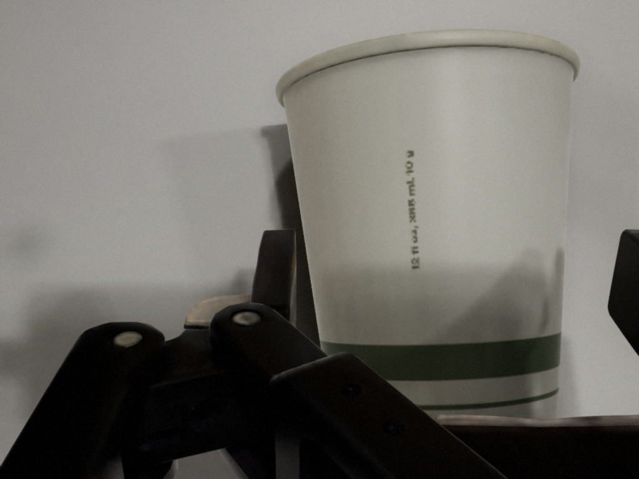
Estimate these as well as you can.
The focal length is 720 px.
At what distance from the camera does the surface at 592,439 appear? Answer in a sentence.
The camera is 9.6 centimetres from the surface at 592,439.
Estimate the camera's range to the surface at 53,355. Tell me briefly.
Approximately 24.9 centimetres.
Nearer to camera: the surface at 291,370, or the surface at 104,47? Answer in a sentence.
Pretty sure it's the surface at 291,370.
